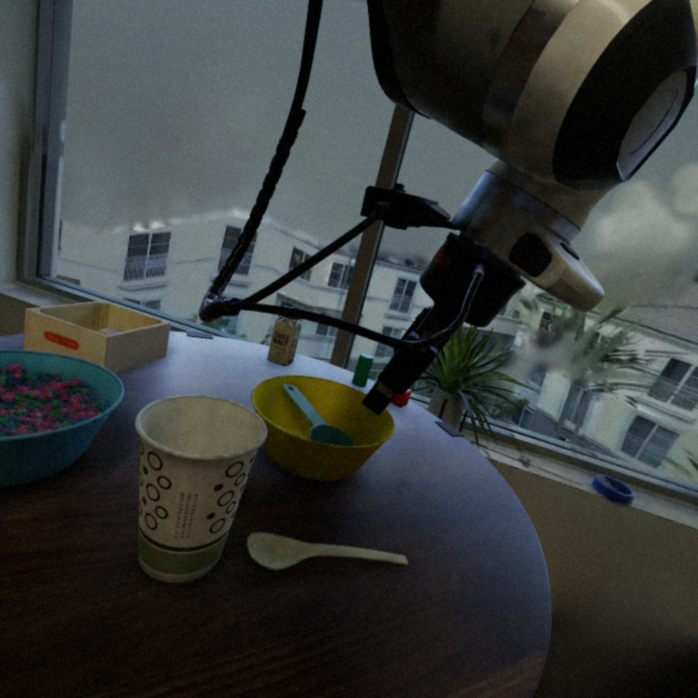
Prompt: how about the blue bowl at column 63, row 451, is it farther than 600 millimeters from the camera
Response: No.

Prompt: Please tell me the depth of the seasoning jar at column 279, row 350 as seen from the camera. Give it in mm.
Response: Close to 766 millimeters.

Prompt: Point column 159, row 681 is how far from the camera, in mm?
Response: Around 227 millimeters.

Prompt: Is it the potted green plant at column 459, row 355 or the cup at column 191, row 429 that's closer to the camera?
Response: The cup sits closer.

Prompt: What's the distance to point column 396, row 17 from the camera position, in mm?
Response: About 225 millimeters from the camera.

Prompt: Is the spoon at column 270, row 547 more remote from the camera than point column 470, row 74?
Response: Yes.

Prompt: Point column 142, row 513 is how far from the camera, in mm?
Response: Estimated at 275 millimeters.

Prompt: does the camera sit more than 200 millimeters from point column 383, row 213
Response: Yes.

